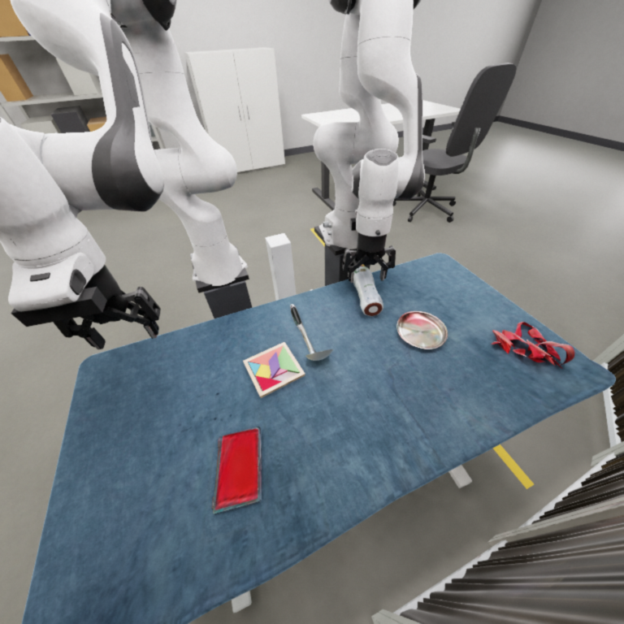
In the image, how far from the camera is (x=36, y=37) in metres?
0.380

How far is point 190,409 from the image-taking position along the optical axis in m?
0.630

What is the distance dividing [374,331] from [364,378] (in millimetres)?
153

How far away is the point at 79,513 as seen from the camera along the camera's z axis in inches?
19.63

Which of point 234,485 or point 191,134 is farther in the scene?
point 191,134

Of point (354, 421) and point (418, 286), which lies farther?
point (418, 286)

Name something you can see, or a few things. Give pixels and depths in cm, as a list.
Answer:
- white bottle (368, 292): 80.1 cm
- red case (236, 457): 54.7 cm
- metal ladle (294, 311): 82.7 cm
- tangram board (288, 377): 67.8 cm
- red ribbon (535, 356): 66.5 cm
- silver metal plate (423, 322): 78.8 cm

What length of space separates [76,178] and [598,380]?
1054mm

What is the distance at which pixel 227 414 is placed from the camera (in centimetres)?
61.9

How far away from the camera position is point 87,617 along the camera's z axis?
40.9 cm

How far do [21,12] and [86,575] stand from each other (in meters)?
0.806

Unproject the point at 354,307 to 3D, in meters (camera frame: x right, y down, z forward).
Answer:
(0.129, -0.014, 0.843)

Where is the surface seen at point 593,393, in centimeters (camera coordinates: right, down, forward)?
(63.2, 18.3, 62.6)

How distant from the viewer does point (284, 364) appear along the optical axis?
697mm

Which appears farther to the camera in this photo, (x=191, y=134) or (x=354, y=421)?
(x=191, y=134)

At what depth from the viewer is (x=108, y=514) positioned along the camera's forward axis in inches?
19.54

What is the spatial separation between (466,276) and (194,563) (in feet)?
3.274

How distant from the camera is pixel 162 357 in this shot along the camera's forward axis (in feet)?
2.421
